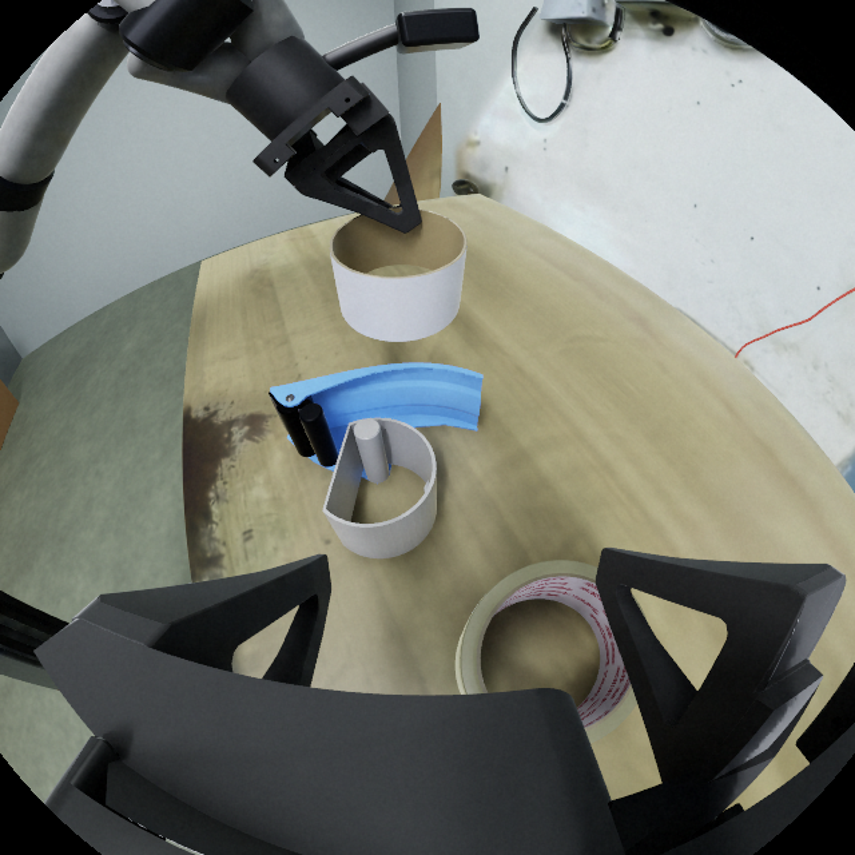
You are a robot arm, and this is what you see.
Robot, how far are your fingertips from the white cardboard tape core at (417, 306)?
Answer: About 0.141 m from the white cardboard tape core.
Robot, how far are your fingertips from the spot at (335, 527)?
Answer: About 0.102 m from the spot at (335, 527).
Robot, how far are your fingertips from the spot at (396, 543)?
Answer: About 0.096 m from the spot at (396, 543).
Robot, how far are your fingertips from the spot at (350, 79)?
Answer: About 0.209 m from the spot at (350, 79).
